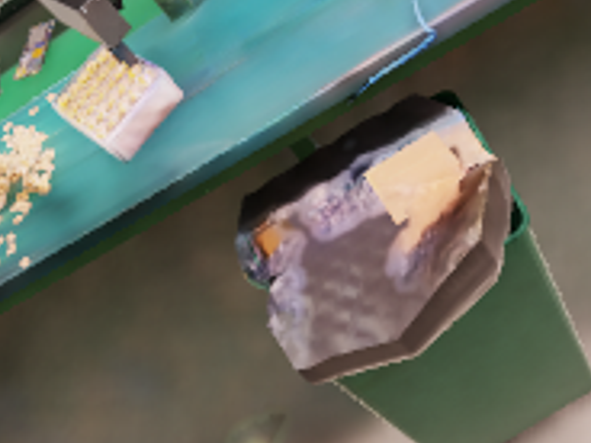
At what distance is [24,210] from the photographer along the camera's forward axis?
1508 millimetres

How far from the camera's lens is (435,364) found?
1446 mm

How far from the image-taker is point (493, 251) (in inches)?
48.73

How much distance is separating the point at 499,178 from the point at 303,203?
11.87 inches

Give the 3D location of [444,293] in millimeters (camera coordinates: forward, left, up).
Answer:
(1217, -176, -88)

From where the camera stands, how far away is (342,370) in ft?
4.223

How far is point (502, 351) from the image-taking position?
1499 millimetres

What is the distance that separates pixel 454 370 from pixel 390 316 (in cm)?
28.4

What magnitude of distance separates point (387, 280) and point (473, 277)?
105mm

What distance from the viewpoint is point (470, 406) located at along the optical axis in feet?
5.215

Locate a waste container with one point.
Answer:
(422,274)

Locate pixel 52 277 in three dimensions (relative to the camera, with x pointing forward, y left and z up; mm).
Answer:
(1483, 382, -89)

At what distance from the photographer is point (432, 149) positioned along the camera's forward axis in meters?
1.352

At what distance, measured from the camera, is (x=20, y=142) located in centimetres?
160.2
